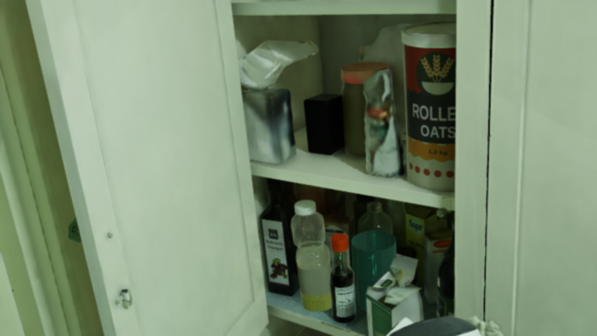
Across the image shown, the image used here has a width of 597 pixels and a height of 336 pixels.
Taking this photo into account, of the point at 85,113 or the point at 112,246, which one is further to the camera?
the point at 112,246

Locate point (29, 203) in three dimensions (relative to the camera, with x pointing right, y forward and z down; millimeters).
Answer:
(-370, 832, 49)

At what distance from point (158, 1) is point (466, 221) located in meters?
0.530

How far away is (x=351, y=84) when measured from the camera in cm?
105.5

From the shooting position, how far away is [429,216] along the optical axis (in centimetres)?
118.7

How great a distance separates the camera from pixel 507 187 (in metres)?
0.824

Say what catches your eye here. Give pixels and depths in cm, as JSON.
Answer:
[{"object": "crumpled silvery bag", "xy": [383, 133], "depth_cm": 96.6}, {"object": "clear bottle", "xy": [319, 294], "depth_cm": 116.0}, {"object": "dark sauce bottle", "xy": [337, 284], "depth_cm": 110.1}, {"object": "crumpled plastic bag", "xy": [253, 72], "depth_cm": 106.0}]

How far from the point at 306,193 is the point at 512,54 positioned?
24.17 inches

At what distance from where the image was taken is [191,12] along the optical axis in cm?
88.9

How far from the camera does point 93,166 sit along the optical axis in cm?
71.3

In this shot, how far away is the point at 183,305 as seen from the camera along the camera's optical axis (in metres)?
0.914

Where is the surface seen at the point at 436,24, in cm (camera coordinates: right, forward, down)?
(21.6, 95.0, -22.5)

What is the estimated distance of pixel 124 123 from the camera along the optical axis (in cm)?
76.6

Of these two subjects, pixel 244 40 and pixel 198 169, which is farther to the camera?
pixel 244 40

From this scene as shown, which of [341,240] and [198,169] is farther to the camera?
[341,240]

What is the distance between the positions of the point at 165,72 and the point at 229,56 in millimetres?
175

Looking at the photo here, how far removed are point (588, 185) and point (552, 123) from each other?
0.092 meters

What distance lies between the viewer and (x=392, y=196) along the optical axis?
0.958 meters
